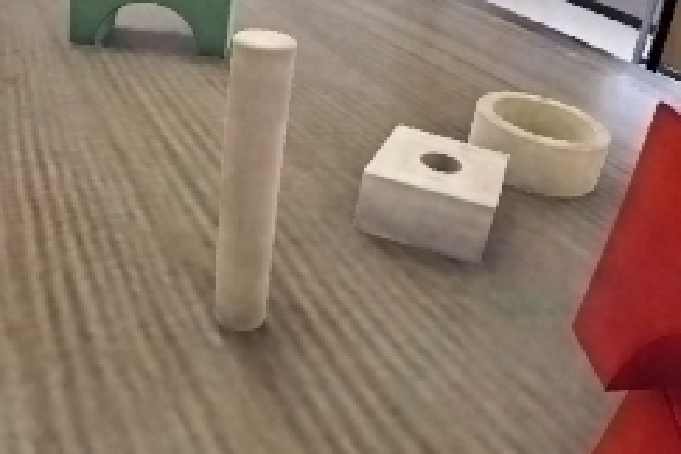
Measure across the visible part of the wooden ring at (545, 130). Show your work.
Actual size ≈ 3.9 cm
Opposite edges: (470, 126), (602, 163)
Apparent size = sqrt((602 - 470)^2 + (163 - 126)^2) = 137 px
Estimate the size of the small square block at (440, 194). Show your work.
Actual size ≈ 2.8 cm
Opposite edges: (364, 173), (495, 210)
Apparent size = sqrt((495 - 364)^2 + (210 - 173)^2) = 136 px
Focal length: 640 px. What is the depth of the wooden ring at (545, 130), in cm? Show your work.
Depth = focal length * actual size / apparent size = 640 * 3.9 / 137 = 18.2 cm
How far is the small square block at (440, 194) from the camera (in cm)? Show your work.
Depth = focal length * actual size / apparent size = 640 * 2.8 / 136 = 13.2 cm
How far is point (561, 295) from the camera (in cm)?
12.7
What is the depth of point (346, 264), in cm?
12.5
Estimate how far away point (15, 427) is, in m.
0.072
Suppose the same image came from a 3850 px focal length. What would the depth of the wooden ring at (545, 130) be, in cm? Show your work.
Depth = focal length * actual size / apparent size = 3850 * 3.9 / 137 = 109.6 cm
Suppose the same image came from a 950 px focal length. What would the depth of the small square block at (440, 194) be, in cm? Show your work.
Depth = focal length * actual size / apparent size = 950 * 2.8 / 136 = 19.6 cm
